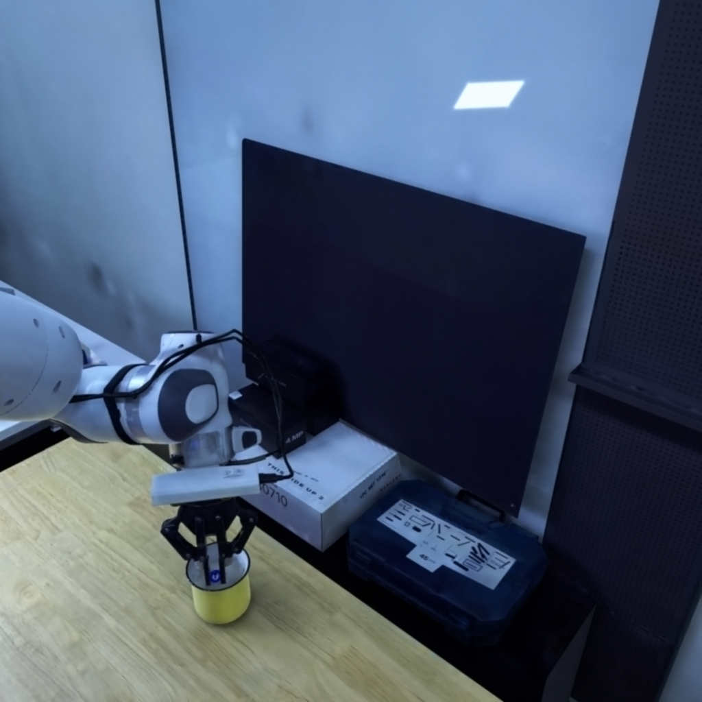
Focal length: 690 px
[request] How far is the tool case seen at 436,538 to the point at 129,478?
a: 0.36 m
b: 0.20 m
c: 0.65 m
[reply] c
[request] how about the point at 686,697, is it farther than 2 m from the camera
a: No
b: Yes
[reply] a
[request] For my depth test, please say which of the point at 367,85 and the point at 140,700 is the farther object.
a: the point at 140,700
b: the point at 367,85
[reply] b
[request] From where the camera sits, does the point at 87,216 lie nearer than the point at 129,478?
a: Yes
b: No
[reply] b
